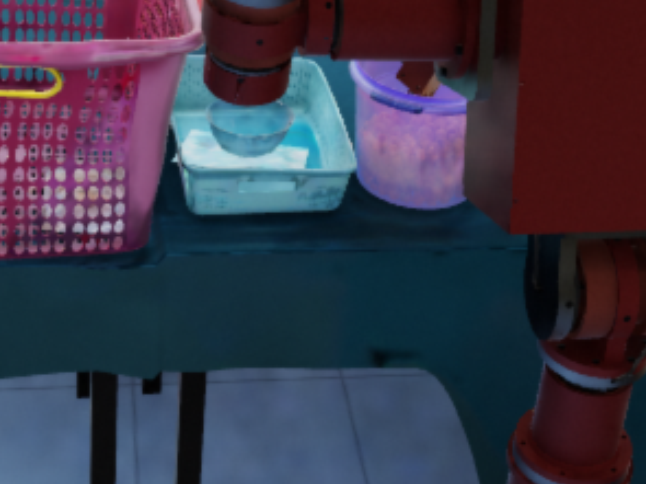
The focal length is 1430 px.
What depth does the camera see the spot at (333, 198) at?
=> ~188 cm
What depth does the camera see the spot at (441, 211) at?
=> ~192 cm
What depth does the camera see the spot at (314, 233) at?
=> ~185 cm
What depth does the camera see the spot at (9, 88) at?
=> ~213 cm
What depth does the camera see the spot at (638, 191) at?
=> ~140 cm
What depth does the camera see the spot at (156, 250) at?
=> ~181 cm
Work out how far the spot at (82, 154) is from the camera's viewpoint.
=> ~199 cm
